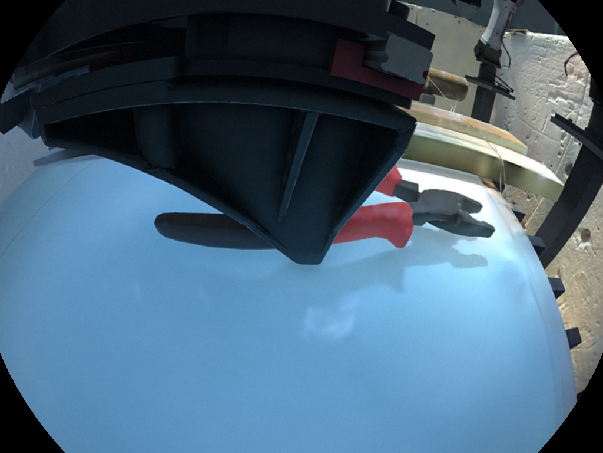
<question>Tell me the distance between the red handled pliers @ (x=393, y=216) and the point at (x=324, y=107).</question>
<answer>about 7.6 cm</answer>
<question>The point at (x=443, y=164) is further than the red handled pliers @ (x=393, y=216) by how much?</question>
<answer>about 9.7 cm</answer>
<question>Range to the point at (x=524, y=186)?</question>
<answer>about 17.5 cm</answer>
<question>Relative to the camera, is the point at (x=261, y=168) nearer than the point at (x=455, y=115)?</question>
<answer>yep</answer>
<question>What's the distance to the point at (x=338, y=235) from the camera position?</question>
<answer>about 10.1 cm</answer>
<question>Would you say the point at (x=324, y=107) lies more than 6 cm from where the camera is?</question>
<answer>nope</answer>
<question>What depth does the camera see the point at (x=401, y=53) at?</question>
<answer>about 2.6 cm</answer>
